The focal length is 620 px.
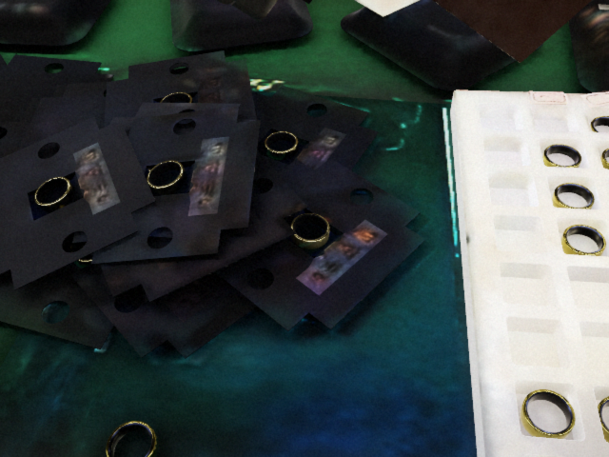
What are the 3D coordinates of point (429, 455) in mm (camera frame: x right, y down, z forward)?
(58, 105, 288)

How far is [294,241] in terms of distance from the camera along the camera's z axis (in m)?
0.368

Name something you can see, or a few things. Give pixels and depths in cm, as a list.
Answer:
- black card [321, 281]: 34.8 cm

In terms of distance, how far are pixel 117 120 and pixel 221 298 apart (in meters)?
0.165

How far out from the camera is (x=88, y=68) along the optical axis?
51.1cm

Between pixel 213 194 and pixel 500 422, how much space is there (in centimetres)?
19.5

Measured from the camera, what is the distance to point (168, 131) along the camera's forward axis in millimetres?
403

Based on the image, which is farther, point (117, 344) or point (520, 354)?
point (117, 344)

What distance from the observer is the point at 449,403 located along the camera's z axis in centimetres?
30.4

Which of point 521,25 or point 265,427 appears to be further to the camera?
point 265,427

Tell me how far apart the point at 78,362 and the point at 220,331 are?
7.6 cm

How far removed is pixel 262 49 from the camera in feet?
1.725

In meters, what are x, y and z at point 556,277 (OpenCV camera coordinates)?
(0.134, 0.026, 0.330)

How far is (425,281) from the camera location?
0.354m

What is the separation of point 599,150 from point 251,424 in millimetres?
284

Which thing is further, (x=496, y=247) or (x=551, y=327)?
(x=496, y=247)

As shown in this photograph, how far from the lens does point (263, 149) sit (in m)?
0.436

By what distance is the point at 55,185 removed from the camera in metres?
0.389
